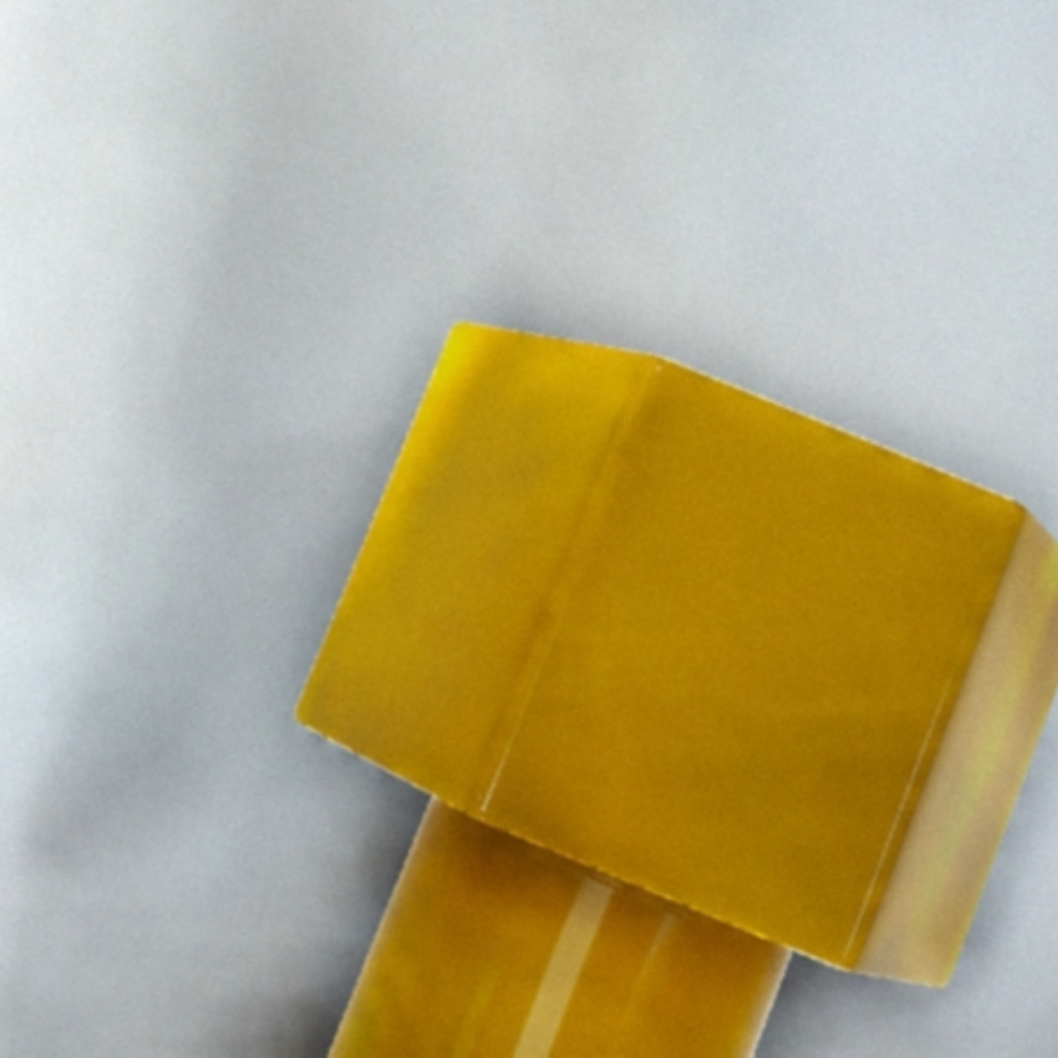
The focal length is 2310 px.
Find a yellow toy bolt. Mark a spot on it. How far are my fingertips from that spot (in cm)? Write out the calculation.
Where the fingertips would meet: pixel (562, 936), depth ≈ 9.3 cm
Yellow toy bolt: pixel (764, 694), depth ≈ 8.2 cm
Ahead = object depth - fingertip depth = 8.2 - 9.3 = -1.1 cm
Right of the fingertips ≈ 0.7 cm
Down from the fingertips ≈ -1.2 cm
Straight-line distance = sqrt(ahead^2 + right^2 + down^2) = sqrt((-1.1)^2 + 0.7^2 + (-1.2)^2) = 1.8 cm
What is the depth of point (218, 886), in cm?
10.6
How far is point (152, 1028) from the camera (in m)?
0.106
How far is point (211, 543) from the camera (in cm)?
10.8
